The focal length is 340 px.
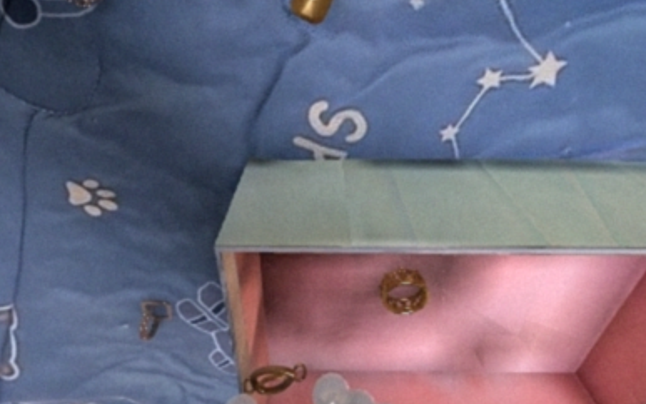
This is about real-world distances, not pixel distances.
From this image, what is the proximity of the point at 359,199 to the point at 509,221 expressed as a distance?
0.05 meters

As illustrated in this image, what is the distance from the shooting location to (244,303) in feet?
0.45

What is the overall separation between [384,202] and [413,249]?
2.2cm

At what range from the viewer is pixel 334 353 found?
0.21m

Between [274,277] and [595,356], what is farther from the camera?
[595,356]

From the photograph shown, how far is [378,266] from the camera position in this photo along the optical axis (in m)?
0.17

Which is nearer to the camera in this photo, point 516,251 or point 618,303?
point 516,251

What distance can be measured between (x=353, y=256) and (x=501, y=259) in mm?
74

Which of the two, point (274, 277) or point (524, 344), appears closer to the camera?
point (274, 277)

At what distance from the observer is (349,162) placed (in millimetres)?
140

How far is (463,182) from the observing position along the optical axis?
0.423 feet

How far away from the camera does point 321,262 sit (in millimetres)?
173

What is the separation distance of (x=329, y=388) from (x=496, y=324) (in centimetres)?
14.8

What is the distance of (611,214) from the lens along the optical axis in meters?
0.12

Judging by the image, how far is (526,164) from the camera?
14.2 centimetres

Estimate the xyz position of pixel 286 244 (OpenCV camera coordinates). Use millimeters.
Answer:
(-11, 12, 99)

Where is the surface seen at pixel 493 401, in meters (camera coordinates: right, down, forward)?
(0.100, 0.116, 0.212)
